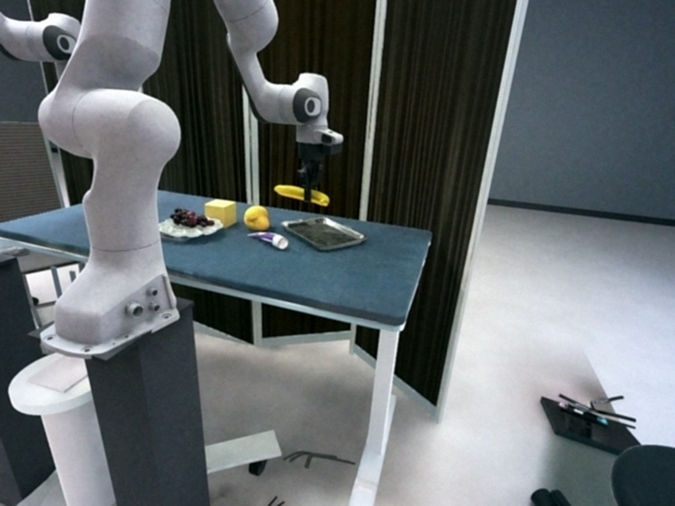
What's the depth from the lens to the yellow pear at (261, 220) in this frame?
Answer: 1.18 metres
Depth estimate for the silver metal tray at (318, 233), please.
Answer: 1.21 metres
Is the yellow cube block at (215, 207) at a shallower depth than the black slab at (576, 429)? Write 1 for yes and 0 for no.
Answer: 1
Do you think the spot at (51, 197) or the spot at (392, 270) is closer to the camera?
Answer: The spot at (392, 270)
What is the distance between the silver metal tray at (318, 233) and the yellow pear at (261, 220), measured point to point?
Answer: 0.18 metres
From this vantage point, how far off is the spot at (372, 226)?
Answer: 1.32 metres
